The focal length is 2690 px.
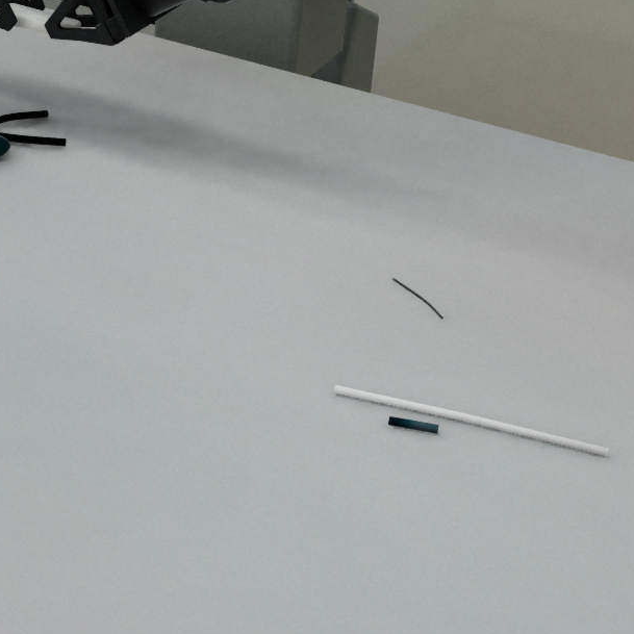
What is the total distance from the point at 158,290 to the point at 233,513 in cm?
34.8

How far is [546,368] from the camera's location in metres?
2.158

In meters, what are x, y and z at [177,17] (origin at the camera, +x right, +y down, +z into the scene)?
(-0.149, -0.319, 2.855)

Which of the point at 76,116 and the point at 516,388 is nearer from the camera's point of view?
the point at 516,388

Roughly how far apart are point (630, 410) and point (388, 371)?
0.630 feet

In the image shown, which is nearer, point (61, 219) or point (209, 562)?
point (209, 562)

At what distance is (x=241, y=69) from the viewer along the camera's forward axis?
8.736ft

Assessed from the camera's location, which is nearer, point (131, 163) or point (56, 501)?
point (56, 501)

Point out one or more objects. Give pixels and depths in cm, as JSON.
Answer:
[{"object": "long white rod", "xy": [559, 438], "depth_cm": 204.4}]

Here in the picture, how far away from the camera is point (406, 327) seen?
7.209 feet

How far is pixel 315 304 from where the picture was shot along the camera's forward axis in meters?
2.218

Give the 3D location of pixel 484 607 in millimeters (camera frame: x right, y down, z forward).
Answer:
(114, 198, 1836)

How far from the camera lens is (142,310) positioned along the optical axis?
217.8cm

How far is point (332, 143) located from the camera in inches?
99.22

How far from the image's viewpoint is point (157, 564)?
6.049 feet

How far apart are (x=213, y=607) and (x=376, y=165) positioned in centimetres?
76.9

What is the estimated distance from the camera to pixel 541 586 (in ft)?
6.125

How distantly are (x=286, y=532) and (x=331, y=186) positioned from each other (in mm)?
599
